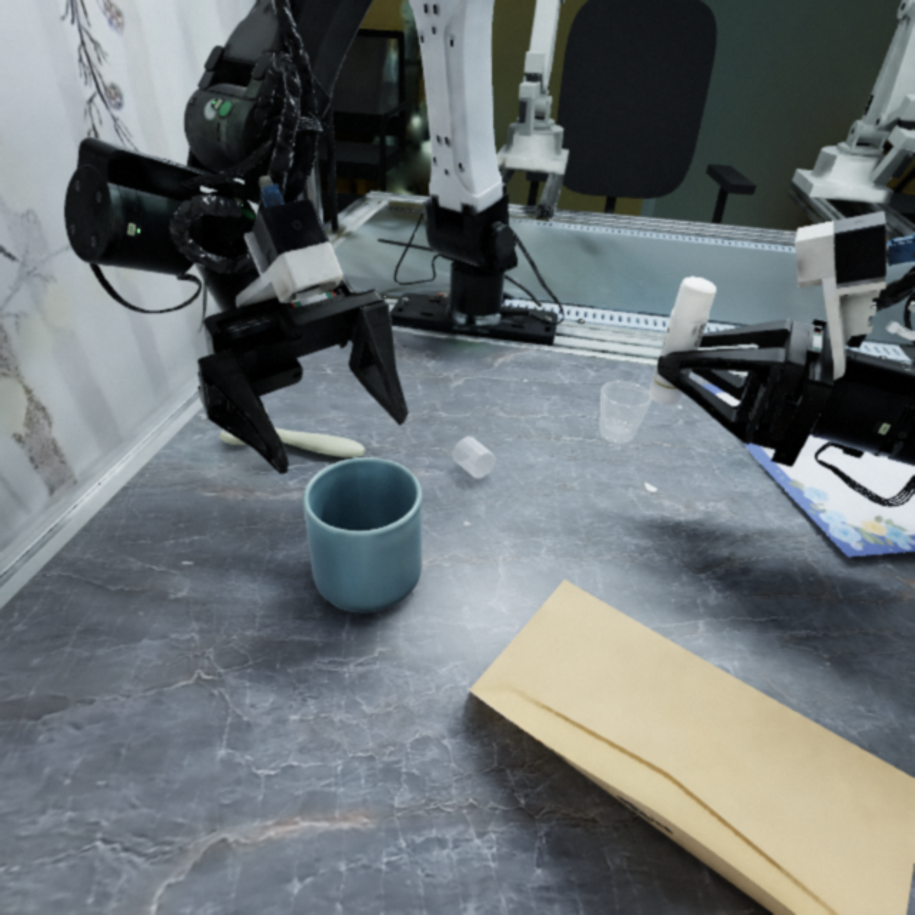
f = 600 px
Input: How far away does the tan envelope sit from the point where this was shot? In centimetres, please. A rough figure will do.
Output: The camera sees the tan envelope at a depth of 32 cm.
Input: How far away does the peeler at pixel (348, 446) sit from the point where this was shot? In centimetres, please. A rough figure will do.
Output: The camera sees the peeler at pixel (348, 446) at a depth of 52 cm.
Input: How far away does the white glue stick at pixel (681, 336) sit from the point where this was shot? In centimetres, please. A rough figure will do.
Output: The camera sees the white glue stick at pixel (681, 336) at a depth of 42 cm.
Input: How far away does the teal cup at pixel (360, 542) sit from the point where this was shot? In centimetres, please. A rough figure will do.
Output: The camera sees the teal cup at pixel (360, 542) at a depth of 35 cm.
